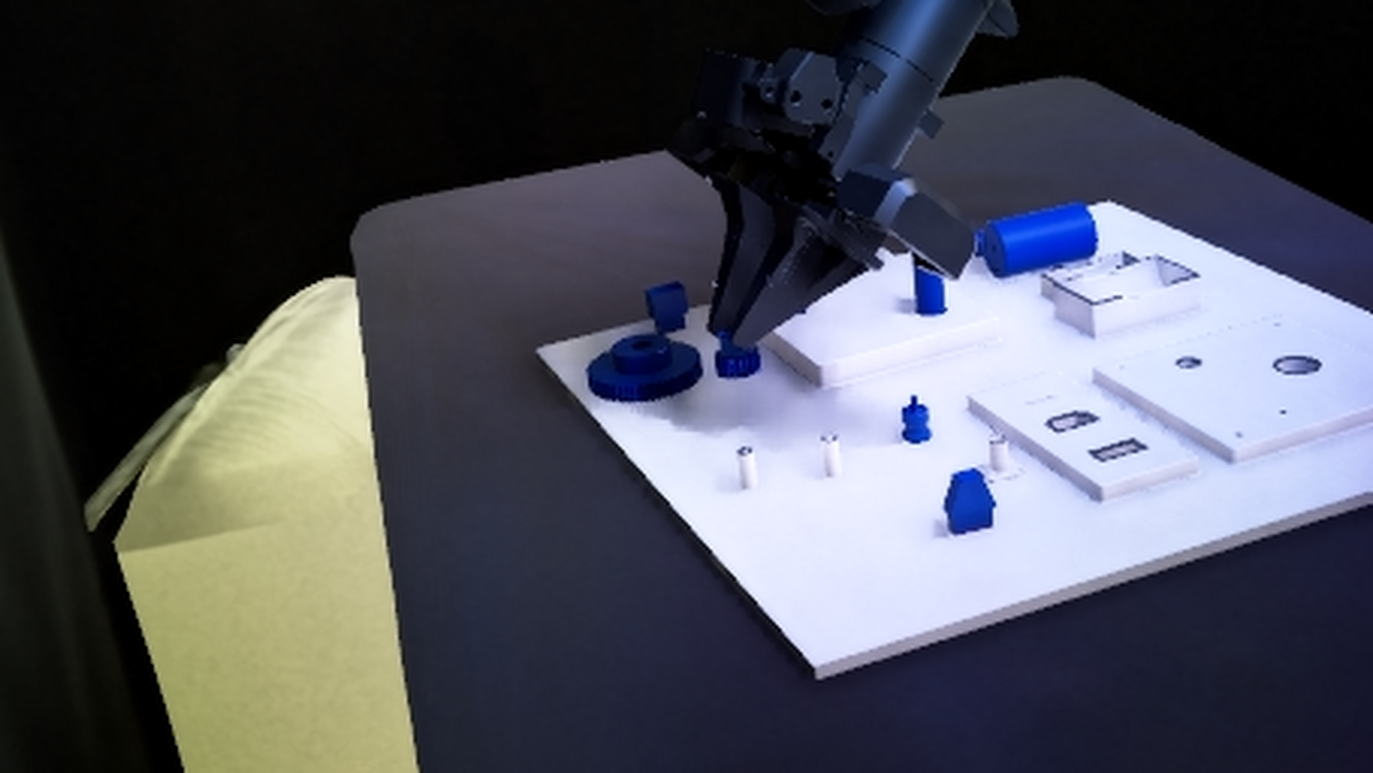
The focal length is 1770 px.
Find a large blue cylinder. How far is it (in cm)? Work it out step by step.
Position in the image: (1051, 227)
Edges: (983, 253), (1095, 228)
Apparent span = sqrt((1095 - 983)^2 + (253 - 228)^2) = 115 px
Physical span ≈ 6.4 cm
Distance = focal length * physical span / apparent span = 1770 * 6.4 / 115 = 98.5 cm
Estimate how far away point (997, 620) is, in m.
0.70
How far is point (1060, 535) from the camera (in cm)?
74.5
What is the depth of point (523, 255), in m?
1.20
